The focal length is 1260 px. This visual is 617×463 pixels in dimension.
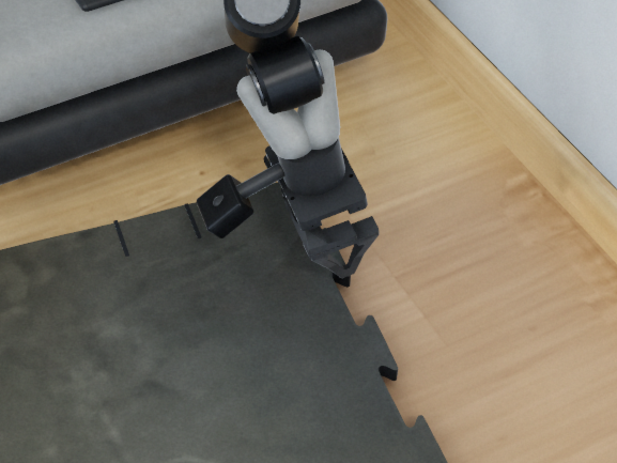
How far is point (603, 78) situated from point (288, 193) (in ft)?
1.11

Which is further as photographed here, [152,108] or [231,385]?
[152,108]

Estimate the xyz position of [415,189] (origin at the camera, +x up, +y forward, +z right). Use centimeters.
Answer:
(4.5, 135.3, 11.5)

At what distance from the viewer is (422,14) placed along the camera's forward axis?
57.78 inches

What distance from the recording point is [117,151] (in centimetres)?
137.9

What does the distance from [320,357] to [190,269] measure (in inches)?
6.37

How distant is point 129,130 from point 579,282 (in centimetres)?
48.5

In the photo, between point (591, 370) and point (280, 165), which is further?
point (591, 370)

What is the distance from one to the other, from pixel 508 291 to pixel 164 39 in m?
0.43

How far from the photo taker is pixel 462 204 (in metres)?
1.34

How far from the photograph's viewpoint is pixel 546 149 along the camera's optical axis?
1332mm

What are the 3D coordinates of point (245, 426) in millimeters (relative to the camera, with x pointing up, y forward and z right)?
(-170, 1103, -55)

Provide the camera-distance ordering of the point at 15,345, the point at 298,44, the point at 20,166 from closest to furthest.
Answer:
the point at 298,44
the point at 15,345
the point at 20,166

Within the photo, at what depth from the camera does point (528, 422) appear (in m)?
1.16

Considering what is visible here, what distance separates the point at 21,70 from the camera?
1.20 metres

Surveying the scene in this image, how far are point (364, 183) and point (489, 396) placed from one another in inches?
11.65

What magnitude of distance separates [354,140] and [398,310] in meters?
0.24

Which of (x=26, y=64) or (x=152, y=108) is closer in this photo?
(x=26, y=64)

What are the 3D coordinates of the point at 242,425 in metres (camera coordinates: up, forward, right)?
(-0.170, 1.104, -0.058)

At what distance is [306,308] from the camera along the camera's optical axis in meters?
1.20

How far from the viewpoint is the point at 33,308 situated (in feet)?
3.89

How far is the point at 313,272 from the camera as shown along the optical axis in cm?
122.6

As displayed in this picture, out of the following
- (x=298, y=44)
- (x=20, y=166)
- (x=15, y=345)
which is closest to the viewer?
(x=298, y=44)
